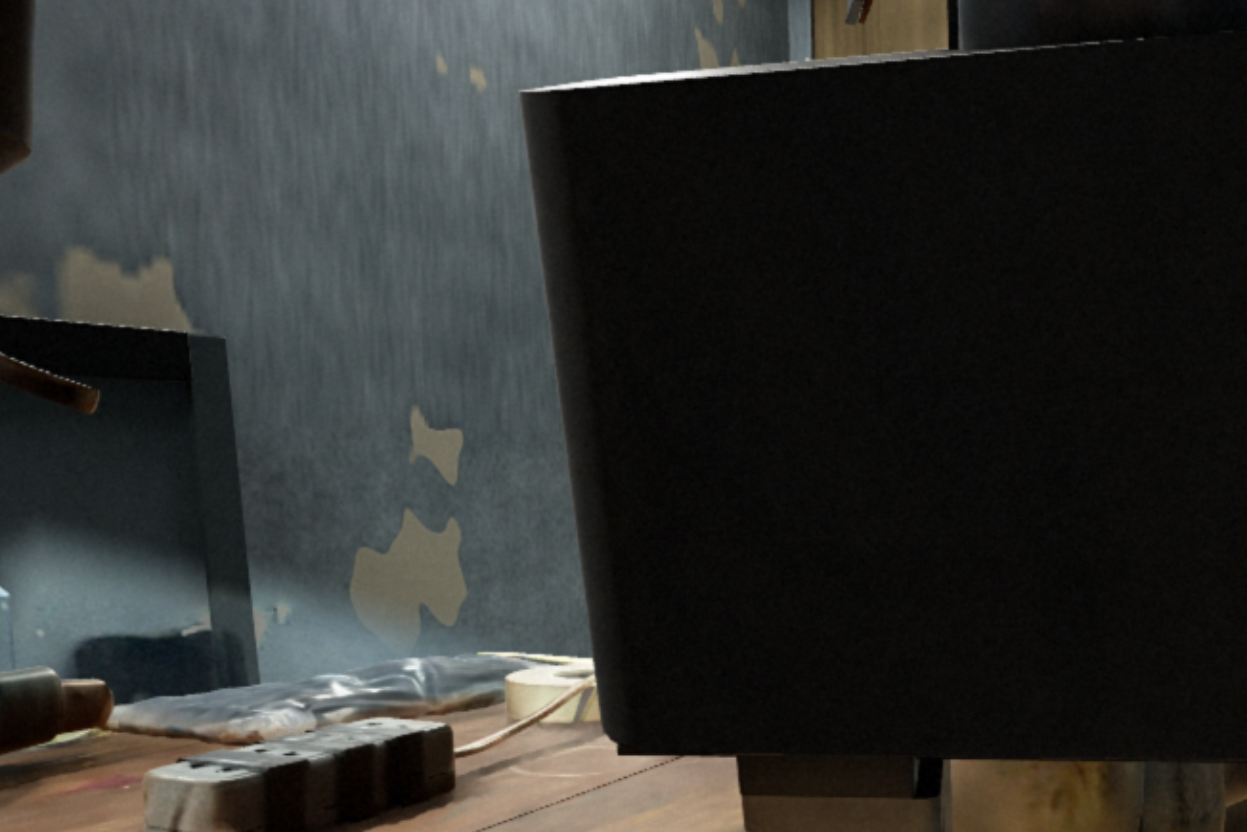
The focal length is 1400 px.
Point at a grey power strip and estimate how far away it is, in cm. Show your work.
Location: (268, 815)
Edge pixels: (144, 822), (454, 753)
Size in the image = √((454 - 144)² + (822 - 753)²) = 318 px
True size ≈ 12.6 cm
Distance = focal length · true size / size in the image = 1400 · 12.6 / 318 = 55.5 cm
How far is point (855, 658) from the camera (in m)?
0.173
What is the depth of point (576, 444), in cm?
17.1
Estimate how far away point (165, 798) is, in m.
0.507
